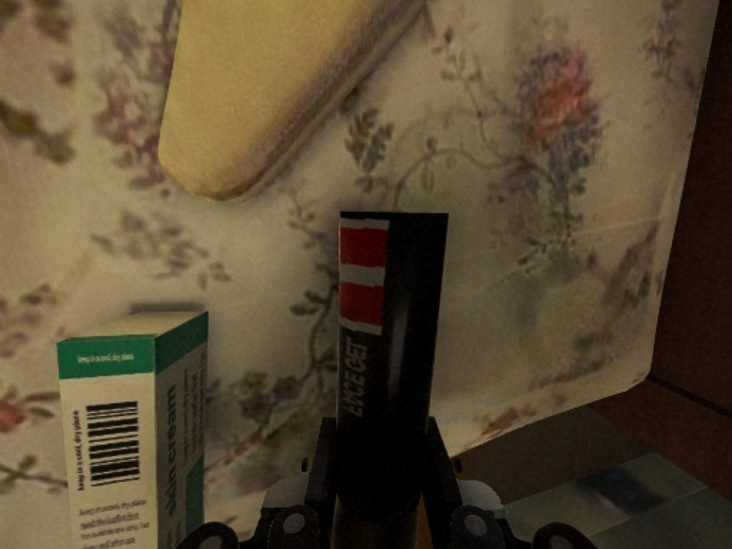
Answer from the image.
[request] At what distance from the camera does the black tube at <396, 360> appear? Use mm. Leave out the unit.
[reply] 96
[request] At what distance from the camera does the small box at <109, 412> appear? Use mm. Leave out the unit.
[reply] 92
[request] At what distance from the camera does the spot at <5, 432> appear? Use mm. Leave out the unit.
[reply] 114
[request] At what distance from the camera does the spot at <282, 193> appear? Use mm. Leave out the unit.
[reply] 121
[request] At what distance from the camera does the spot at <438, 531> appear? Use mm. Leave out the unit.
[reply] 86
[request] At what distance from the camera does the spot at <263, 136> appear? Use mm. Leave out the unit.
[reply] 89
